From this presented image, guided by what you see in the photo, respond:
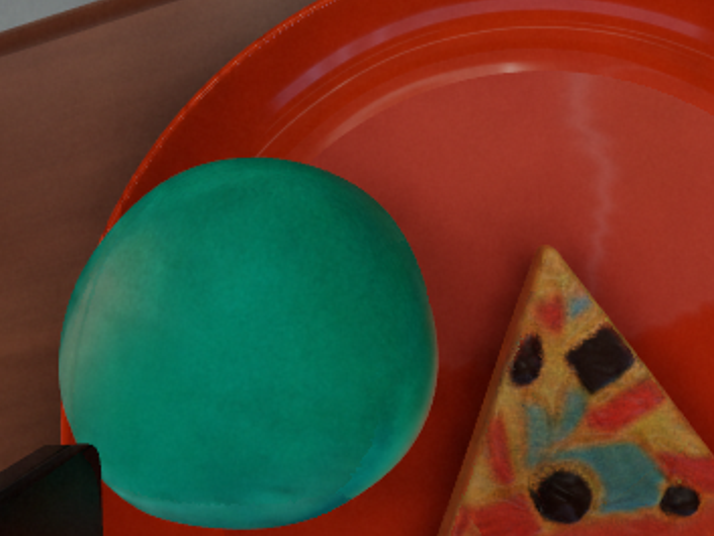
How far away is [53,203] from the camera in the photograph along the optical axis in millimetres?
219

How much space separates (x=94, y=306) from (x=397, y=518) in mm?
83

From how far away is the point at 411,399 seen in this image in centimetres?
16.3

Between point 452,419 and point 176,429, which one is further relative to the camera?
point 452,419

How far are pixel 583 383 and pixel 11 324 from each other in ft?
0.393

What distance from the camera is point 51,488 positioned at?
0.106 m

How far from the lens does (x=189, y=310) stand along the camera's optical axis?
152 millimetres

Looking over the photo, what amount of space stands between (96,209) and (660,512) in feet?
0.424

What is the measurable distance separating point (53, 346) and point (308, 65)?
80mm

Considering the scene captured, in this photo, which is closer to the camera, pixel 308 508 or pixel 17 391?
pixel 308 508

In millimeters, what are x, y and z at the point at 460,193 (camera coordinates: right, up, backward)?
(21, 15, -206)

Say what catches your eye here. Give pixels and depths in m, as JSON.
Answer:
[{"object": "pizza slice toy", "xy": [557, 460], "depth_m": 0.188}, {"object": "green ball toy", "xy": [257, 354], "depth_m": 0.152}]

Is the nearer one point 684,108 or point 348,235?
point 348,235

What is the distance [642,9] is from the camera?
0.194m

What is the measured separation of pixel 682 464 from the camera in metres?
0.187

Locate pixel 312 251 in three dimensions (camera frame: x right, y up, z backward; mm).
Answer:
(-7, 2, -156)

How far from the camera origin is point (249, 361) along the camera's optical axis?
15.2cm

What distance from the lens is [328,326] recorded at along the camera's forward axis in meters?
0.155
